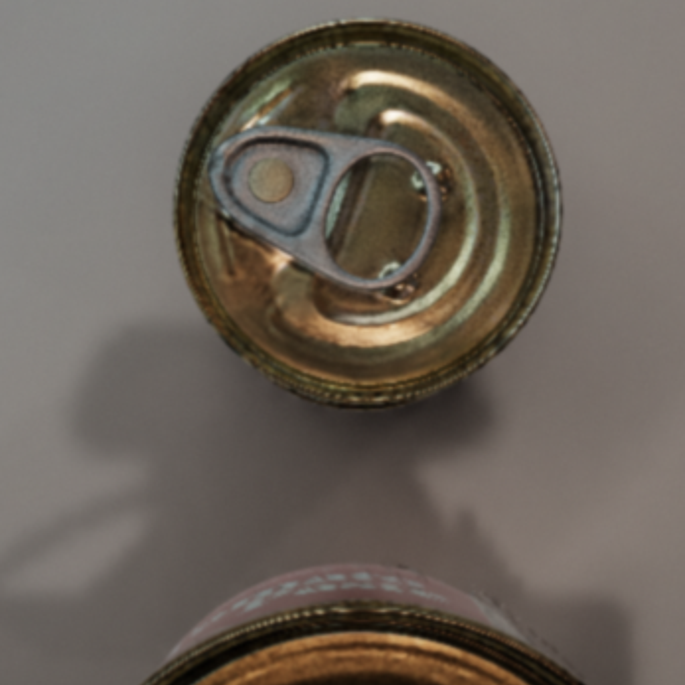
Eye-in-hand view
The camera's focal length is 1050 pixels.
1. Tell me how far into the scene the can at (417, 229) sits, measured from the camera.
0.152 meters.
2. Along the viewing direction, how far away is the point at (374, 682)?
0.085 meters.
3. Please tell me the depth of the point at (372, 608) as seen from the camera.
0.082 meters.
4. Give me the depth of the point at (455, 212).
0.152 meters.
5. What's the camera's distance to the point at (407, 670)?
0.085 meters.
